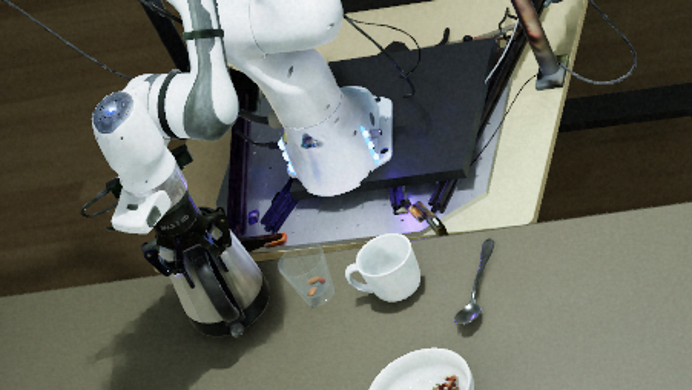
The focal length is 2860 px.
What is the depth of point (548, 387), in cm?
419.2
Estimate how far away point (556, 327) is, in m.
4.273
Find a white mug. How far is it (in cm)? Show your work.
Location: (388, 257)
Edge pixels: (362, 248), (415, 288)
Size in pixels = sqrt((415 - 362)^2 + (288 - 248)^2) = 66 px
Actual size: about 10.5 cm
Depth = focal length * actual size / size in pixels = 2860 * 10.5 / 66 = 455.0 cm
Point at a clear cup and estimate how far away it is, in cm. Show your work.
Location: (318, 283)
Edge pixels: (293, 245), (322, 303)
Size in pixels = sqrt((322 - 293)^2 + (303 - 245)^2) = 65 px
Actual size: about 10.1 cm
Depth = focal length * actual size / size in pixels = 2860 * 10.1 / 65 = 444.4 cm
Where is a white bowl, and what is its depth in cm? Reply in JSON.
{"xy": [424, 367], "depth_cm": 424.7}
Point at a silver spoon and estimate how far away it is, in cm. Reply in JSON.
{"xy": [471, 307], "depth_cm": 436.0}
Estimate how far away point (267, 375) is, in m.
4.415
